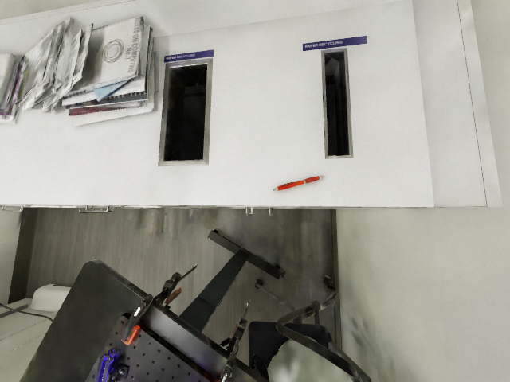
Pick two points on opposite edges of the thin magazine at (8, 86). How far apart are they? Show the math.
Real size: about 17.5 cm
Edge pixels: (2, 108), (16, 64)
Size in pixels = sqrt((16 - 2)^2 + (108 - 64)^2) = 46 px
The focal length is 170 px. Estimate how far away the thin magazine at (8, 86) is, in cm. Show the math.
Depth = focal length * real size / size in pixels = 170 * 17.5 / 46 = 64.7 cm
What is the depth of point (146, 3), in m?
0.48
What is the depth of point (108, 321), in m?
0.38
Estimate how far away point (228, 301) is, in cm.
126.9
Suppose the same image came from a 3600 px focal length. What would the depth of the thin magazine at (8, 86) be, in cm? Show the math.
Depth = focal length * real size / size in pixels = 3600 * 17.5 / 46 = 1369.6 cm
